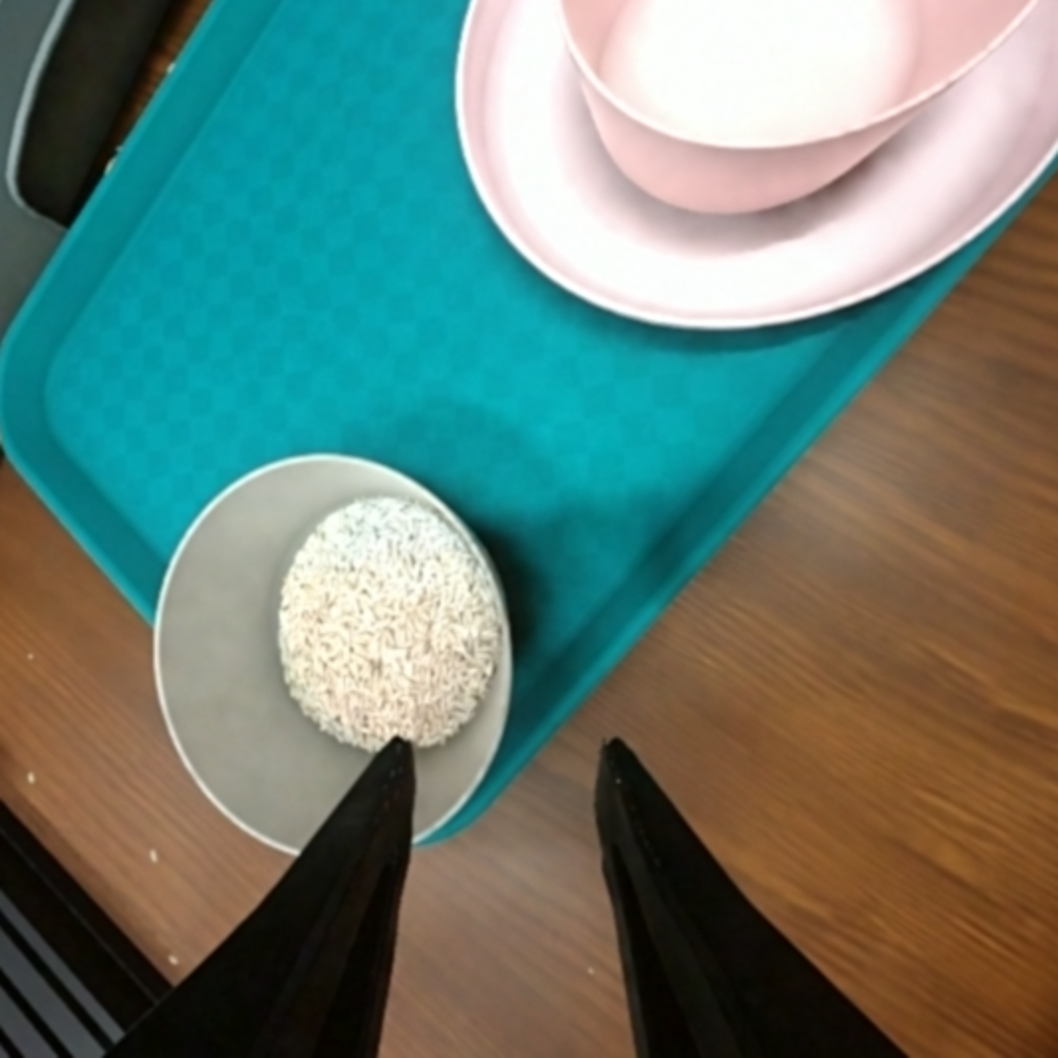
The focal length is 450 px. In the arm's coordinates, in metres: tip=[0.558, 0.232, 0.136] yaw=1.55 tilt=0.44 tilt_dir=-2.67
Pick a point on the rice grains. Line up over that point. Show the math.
Rice grains: at (378, 588)
Where the gripper would land: (558, 634)
Offset right in the picture ≈ -0.064 m
Offset up in the picture ≈ 0.018 m
Picture right, in the arm's axes = (cos(yaw), sin(yaw)) = (cos(1.55), sin(1.55)) = (0.021, 1.000)
Picture up, in the arm's axes = (-sin(yaw), cos(yaw)) = (-1.000, 0.021)
Move = offset right × picture right + offset up × picture up = -0.064 × (0.021, 1.000) + 0.018 × (-1.000, 0.021) = (-0.019, -0.064) m
Goal = tip + move = (0.558, 0.232) + (-0.019, -0.064) = (0.539, 0.168) m
Distance to move = √((-0.019)² + (-0.064)²) = 0.067 m
Lined up before moving (within 0.02 m)? 0.067 ≥ 0.02, so no
